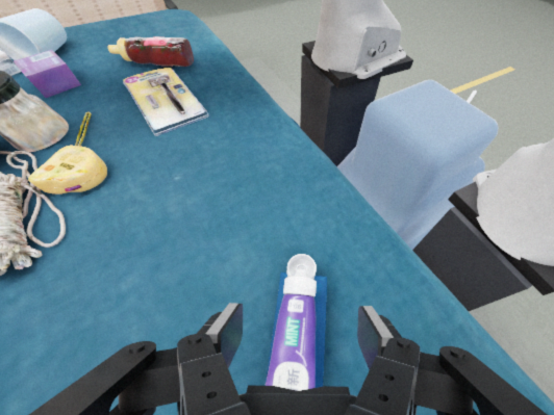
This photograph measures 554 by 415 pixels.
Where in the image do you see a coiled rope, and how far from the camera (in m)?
(2,249), 0.333 m

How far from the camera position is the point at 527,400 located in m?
0.060

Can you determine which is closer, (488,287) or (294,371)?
(294,371)

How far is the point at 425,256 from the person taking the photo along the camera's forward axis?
0.449 meters

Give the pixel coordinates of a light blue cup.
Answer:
[40, 34]

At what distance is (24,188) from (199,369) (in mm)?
486

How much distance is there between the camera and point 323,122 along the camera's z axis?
64.7 centimetres

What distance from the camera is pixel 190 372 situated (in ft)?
0.247

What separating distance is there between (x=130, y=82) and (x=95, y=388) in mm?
618

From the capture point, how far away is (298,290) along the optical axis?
23.7 cm

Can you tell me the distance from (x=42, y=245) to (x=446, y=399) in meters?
0.456

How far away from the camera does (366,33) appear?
0.488 metres

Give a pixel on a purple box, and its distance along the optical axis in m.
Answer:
[49,78], 0.551 m

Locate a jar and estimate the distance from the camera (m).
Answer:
(23,132), 0.451 m

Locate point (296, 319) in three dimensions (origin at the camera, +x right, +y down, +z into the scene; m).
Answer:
(0.022, 0.104, 0.228)

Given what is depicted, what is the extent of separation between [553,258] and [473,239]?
0.287 feet

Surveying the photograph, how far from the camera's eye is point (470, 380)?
70mm

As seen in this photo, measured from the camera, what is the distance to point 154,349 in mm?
98

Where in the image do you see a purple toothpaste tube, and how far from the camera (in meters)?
(297, 356), 0.219 meters

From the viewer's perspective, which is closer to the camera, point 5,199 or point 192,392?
point 192,392

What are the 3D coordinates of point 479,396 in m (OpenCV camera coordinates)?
(0.061, 0.057, 0.065)

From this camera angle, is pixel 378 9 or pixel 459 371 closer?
pixel 459 371
